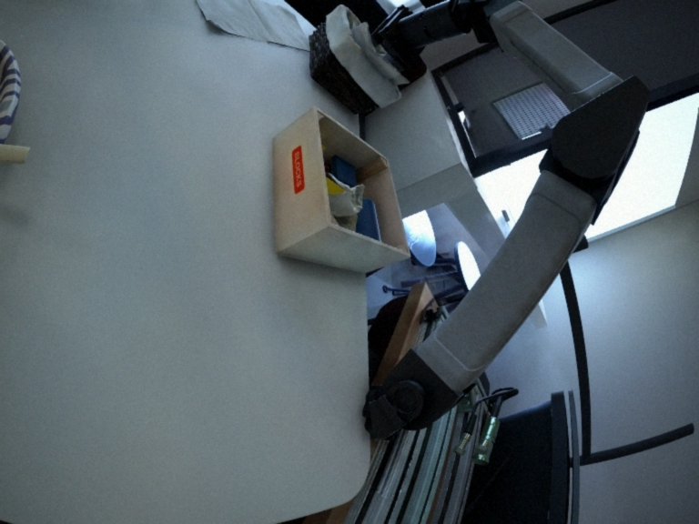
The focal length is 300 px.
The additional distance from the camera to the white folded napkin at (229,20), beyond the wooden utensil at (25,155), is 212 mm.
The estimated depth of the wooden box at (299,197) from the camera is 246 mm.
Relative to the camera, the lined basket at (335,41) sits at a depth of 349 mm.
